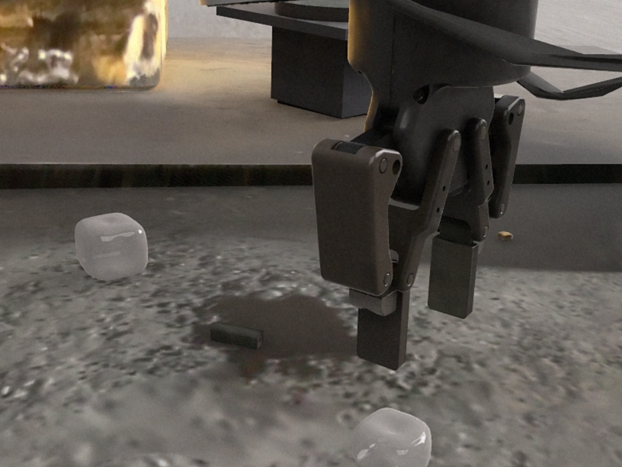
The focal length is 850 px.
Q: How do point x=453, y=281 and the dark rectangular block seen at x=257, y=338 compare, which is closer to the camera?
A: point x=453, y=281
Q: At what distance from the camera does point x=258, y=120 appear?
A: 1010 millimetres
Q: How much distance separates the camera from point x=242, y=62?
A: 1422 millimetres
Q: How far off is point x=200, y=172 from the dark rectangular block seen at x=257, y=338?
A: 322 millimetres
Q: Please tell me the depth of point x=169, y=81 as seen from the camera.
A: 1236 millimetres
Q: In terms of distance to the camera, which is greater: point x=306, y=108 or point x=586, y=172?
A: point x=306, y=108
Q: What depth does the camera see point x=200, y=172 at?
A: 817 millimetres
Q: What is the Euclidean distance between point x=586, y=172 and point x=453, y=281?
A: 521 millimetres
